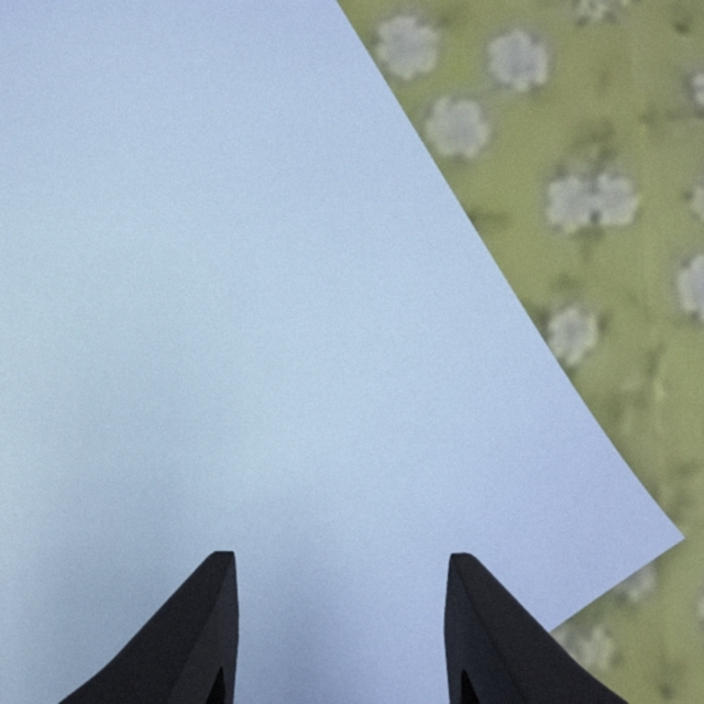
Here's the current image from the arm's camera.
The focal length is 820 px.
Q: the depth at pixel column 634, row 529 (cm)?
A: 25.1 centimetres
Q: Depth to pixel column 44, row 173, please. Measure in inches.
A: 9.8 inches
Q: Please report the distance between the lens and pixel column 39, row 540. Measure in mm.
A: 231 millimetres
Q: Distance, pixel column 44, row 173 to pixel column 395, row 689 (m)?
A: 0.185 metres
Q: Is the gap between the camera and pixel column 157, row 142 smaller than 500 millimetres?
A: yes
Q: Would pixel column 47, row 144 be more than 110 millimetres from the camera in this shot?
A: yes
